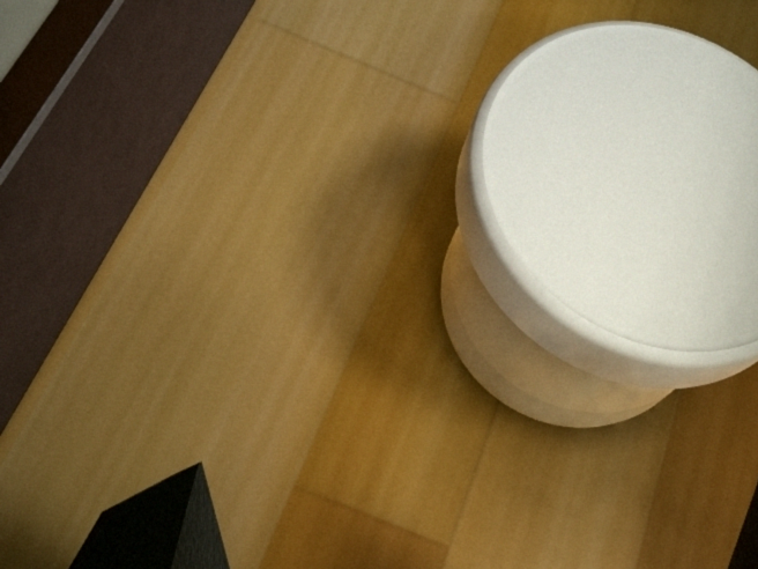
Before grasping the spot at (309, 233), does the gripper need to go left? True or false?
true
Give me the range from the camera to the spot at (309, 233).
Maybe 17.7 cm.
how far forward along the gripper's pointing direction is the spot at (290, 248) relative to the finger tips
7.9 cm more.
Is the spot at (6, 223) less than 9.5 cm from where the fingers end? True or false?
true
